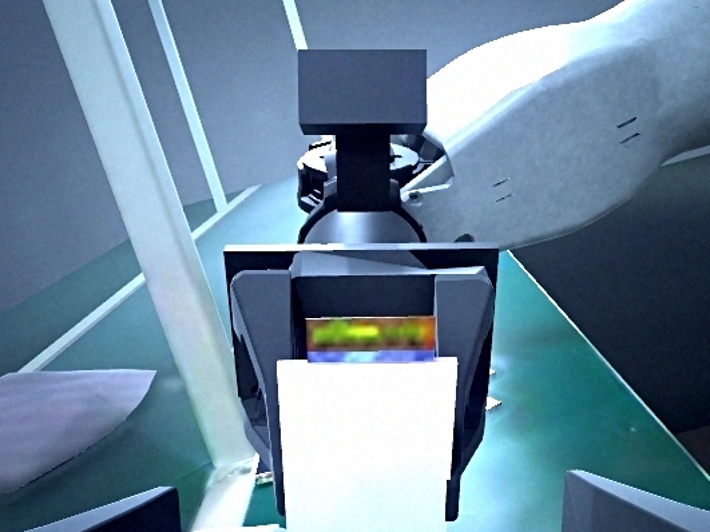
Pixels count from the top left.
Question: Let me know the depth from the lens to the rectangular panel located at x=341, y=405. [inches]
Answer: 7.2 inches

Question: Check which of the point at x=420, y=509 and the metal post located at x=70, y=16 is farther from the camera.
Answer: the metal post located at x=70, y=16

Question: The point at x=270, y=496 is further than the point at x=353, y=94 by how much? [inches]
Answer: 13.3 inches

